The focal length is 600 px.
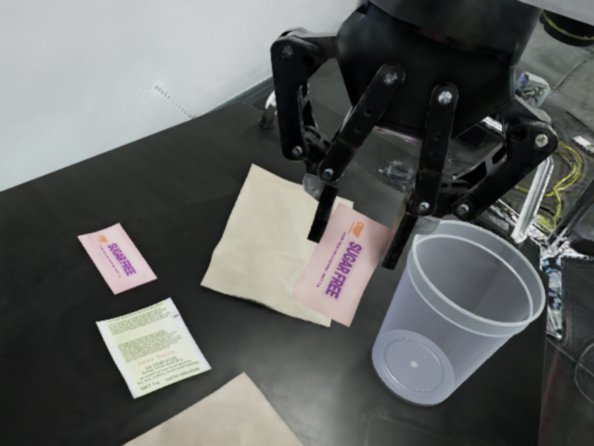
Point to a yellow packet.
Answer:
(157, 338)

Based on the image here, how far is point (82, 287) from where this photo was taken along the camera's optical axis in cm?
43.3

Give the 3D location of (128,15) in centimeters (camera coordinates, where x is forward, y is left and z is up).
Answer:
(156.4, 43.7, 53.9)

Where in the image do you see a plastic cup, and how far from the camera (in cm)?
(436, 304), 36.8 cm

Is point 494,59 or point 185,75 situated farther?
point 185,75

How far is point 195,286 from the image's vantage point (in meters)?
0.46

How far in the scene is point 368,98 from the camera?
0.889 ft

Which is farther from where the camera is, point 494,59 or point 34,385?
point 34,385

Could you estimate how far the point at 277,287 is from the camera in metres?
0.48

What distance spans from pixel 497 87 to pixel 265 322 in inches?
10.22

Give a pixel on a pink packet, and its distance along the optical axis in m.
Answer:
(351,269), 0.332 m

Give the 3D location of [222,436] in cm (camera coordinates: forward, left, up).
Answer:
(37.6, 4.7, -13.3)

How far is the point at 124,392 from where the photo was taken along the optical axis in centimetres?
38.2

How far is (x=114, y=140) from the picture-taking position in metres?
1.82

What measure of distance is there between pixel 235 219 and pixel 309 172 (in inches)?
9.04

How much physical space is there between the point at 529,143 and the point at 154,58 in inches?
65.06

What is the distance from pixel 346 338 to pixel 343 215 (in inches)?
6.19

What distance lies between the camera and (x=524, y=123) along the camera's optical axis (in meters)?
0.27

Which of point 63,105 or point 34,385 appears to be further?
point 63,105

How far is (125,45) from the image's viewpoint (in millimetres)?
1623
